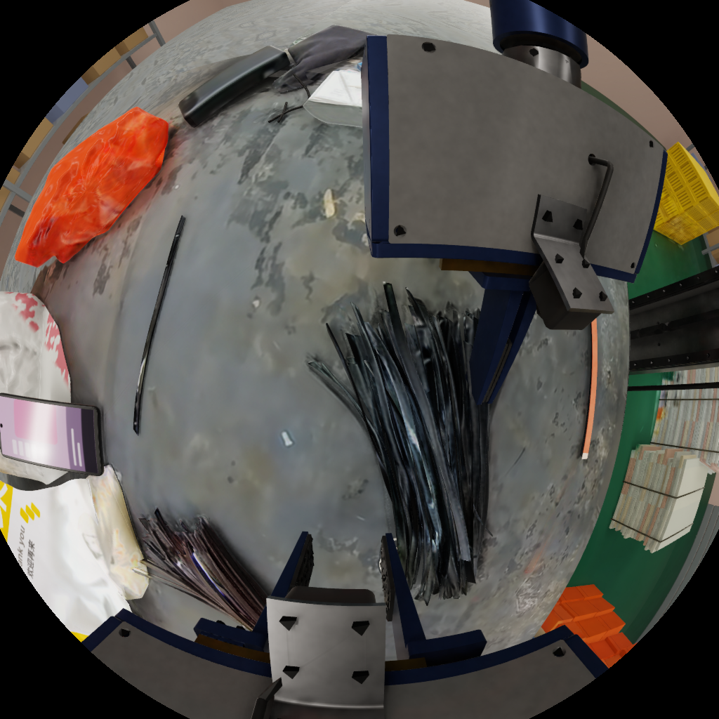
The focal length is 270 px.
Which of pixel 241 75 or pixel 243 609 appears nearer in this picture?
pixel 243 609

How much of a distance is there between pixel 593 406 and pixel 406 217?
24.0cm

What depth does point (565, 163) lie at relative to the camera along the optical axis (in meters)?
0.064

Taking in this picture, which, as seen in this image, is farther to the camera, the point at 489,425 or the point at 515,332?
the point at 489,425

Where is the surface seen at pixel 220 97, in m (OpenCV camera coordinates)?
(-0.173, -0.327, 0.197)

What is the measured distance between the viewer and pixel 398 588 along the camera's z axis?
0.292 feet

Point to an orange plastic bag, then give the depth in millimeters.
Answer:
[104, 188], 175 millimeters

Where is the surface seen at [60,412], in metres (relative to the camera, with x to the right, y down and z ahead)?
(-0.306, 0.054, 0.155)

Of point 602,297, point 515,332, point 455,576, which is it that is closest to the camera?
point 602,297

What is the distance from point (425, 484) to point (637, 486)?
1.481 m

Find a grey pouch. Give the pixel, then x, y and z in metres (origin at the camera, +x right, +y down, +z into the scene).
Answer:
(314, 52), at (-0.058, -0.399, 0.189)

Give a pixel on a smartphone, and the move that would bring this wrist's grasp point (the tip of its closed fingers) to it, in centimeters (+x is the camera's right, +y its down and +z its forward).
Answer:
(76, 444), offset (-28.1, -3.1, 2.2)

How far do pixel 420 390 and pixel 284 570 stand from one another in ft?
0.437

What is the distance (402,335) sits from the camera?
17.7cm

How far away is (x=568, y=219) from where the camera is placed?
7.7 cm

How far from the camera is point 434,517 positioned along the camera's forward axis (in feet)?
0.538

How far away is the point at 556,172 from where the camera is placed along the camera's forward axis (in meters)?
0.067

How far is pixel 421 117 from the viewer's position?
60 mm

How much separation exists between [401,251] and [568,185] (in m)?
0.076

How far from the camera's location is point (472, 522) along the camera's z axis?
166mm
